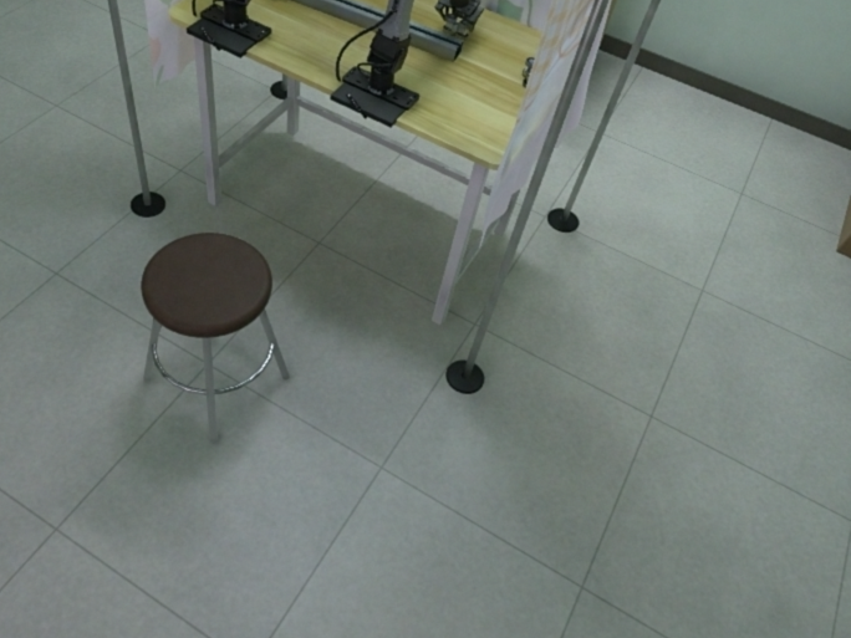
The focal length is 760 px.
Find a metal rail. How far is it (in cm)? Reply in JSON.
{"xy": [314, 0], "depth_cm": 216.0}
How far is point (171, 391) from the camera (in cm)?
219.8
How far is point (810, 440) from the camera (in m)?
2.316
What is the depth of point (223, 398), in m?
2.200
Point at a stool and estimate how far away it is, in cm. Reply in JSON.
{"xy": [177, 289], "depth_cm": 185.1}
